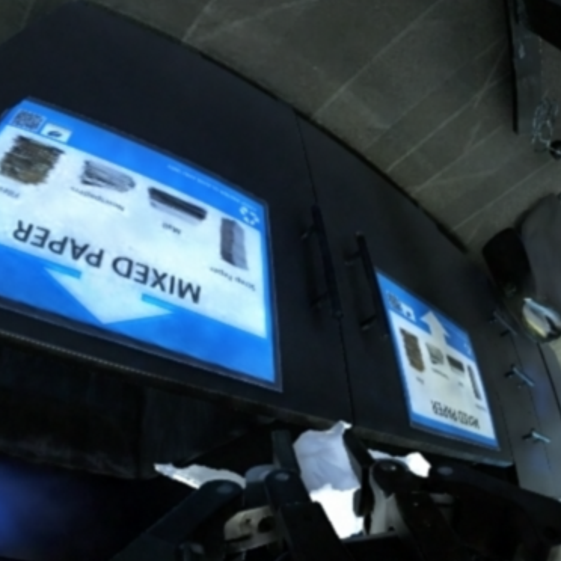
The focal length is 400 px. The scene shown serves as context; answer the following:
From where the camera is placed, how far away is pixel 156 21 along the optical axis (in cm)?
63.5

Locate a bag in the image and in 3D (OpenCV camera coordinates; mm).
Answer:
(548, 243), at (830, -153, 1073)

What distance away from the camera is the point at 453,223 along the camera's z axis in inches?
42.44

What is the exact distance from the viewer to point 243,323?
1.061 ft

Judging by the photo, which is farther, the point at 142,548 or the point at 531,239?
the point at 531,239

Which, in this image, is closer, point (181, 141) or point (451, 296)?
point (181, 141)

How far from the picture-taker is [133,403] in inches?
24.77

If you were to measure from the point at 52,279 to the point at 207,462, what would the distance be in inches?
13.98

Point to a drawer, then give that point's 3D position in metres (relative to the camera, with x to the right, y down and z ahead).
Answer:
(474, 290), at (0.478, 0.007, 0.924)

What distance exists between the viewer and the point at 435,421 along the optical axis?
17.63 inches

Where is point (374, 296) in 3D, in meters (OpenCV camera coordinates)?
(0.105, 0.016, 0.444)

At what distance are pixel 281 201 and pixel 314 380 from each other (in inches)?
9.21

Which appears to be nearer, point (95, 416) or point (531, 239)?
point (95, 416)

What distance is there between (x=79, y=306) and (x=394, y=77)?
30.52 inches

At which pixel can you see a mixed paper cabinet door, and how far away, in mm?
[151, 254], 302 mm

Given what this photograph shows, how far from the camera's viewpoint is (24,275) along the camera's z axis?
0.730 ft

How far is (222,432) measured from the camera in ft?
1.39

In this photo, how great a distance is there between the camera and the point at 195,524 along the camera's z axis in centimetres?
8.6

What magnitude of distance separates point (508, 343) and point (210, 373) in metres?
0.93

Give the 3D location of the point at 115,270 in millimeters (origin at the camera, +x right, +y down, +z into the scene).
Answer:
(-117, -10, 271)
